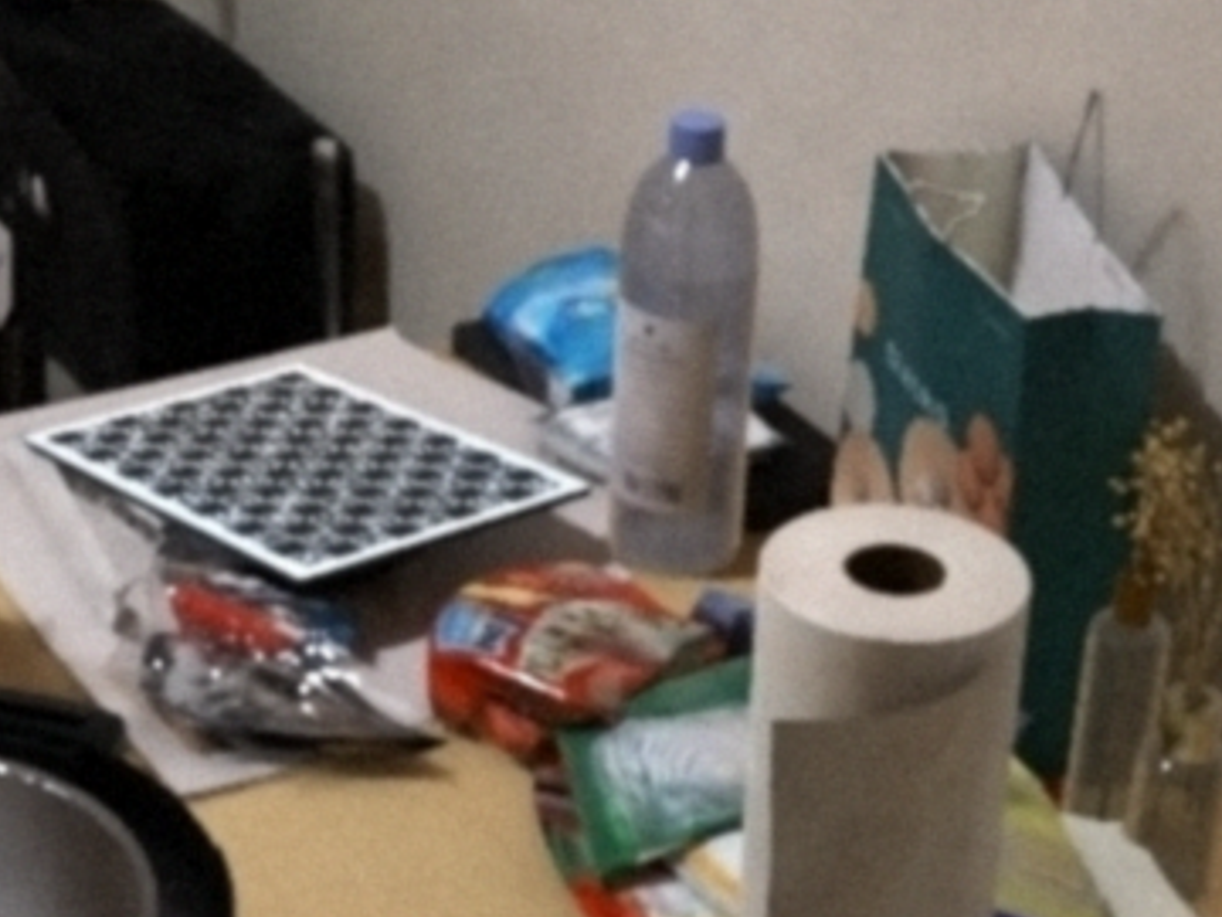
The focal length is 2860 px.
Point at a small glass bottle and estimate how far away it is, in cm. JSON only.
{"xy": [1186, 799], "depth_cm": 137.6}
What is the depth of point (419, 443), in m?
1.709
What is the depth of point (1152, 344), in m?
1.387
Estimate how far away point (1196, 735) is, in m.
1.367
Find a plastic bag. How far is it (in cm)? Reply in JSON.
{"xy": [208, 650], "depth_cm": 149.3}
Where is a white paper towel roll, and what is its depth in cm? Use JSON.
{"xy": [928, 663], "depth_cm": 109.0}
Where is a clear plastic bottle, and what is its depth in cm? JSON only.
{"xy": [663, 266], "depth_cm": 156.2}
